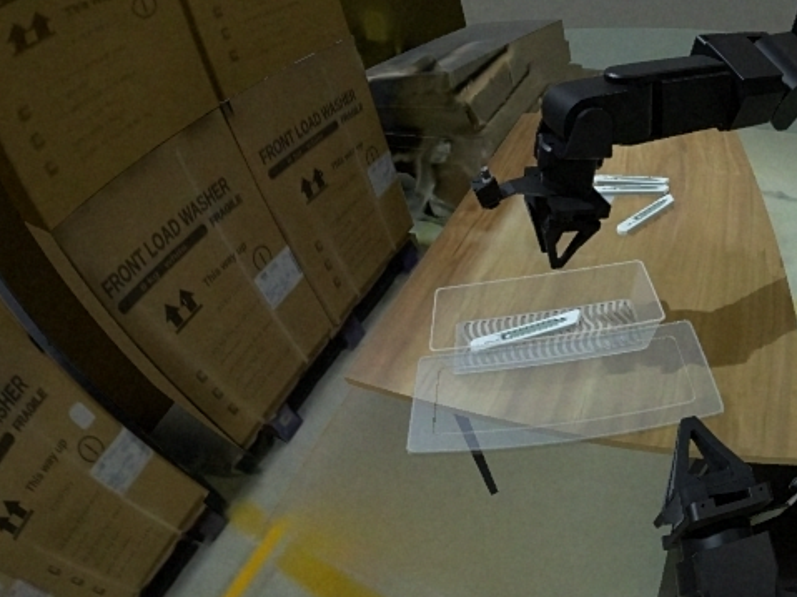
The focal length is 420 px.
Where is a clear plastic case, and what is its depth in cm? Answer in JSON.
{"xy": [633, 281], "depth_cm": 54.9}
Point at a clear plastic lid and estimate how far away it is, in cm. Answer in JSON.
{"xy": [601, 376], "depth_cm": 36.6}
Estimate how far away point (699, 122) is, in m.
0.395
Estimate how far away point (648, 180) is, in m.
0.769
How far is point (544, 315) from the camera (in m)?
0.572
